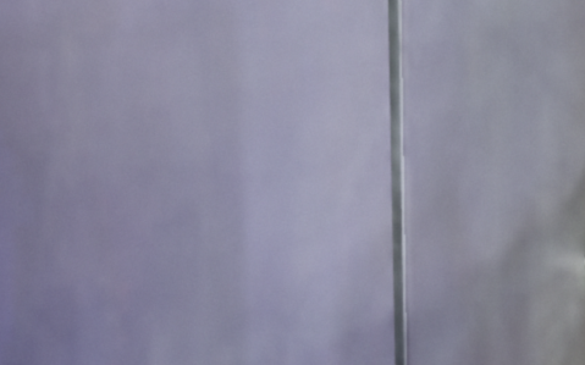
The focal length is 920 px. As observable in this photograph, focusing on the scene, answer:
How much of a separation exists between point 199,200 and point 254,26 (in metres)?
0.037

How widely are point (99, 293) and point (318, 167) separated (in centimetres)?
6.6

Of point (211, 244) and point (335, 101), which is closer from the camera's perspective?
point (211, 244)

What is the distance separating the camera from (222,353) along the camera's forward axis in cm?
18.8

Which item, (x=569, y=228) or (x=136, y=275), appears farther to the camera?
(x=569, y=228)

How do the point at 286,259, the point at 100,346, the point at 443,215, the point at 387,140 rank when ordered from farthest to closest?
the point at 443,215 → the point at 387,140 → the point at 286,259 → the point at 100,346

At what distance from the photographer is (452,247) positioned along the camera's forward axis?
0.266 metres

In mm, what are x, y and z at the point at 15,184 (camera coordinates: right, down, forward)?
(-42, 0, 143)

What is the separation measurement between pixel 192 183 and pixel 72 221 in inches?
1.13

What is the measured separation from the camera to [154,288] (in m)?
0.170

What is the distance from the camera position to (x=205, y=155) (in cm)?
17.6

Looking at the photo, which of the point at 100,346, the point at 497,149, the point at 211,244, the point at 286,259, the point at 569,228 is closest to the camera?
the point at 100,346

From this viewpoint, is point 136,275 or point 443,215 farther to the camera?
point 443,215

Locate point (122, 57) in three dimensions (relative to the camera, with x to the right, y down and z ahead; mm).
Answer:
(-29, -21, 157)

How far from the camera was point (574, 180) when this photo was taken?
34.3 cm

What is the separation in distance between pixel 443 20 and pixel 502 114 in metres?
0.050

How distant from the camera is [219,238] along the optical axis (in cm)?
18.2

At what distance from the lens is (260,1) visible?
18.4cm

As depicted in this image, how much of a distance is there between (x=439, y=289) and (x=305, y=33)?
0.098 m

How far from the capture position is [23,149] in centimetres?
14.3

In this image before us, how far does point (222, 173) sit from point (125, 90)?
31mm

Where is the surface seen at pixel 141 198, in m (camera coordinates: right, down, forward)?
(-0.027, 0.003, 0.164)

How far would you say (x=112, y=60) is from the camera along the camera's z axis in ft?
0.509
